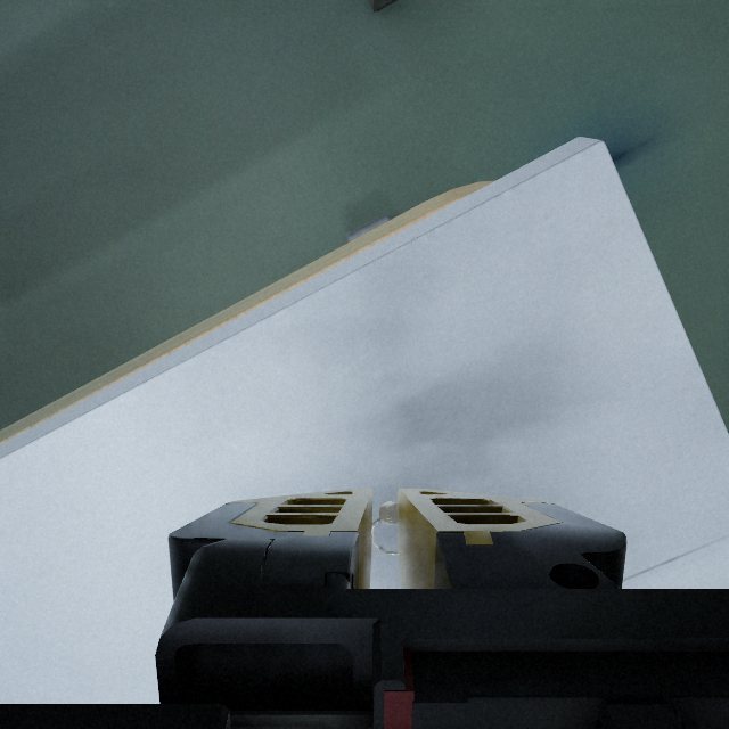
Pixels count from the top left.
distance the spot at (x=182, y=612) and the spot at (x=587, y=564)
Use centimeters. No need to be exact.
About 5cm.
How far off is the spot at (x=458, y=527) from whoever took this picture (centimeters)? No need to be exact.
About 11cm.
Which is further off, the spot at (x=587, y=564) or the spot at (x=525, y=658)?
The spot at (x=587, y=564).
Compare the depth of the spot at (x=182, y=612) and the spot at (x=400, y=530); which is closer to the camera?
The spot at (x=182, y=612).
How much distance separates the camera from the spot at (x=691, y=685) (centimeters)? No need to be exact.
About 7cm.
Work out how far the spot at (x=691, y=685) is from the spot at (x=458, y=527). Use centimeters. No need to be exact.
About 4cm.
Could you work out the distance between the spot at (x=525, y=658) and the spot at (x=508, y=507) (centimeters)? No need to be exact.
About 6cm.
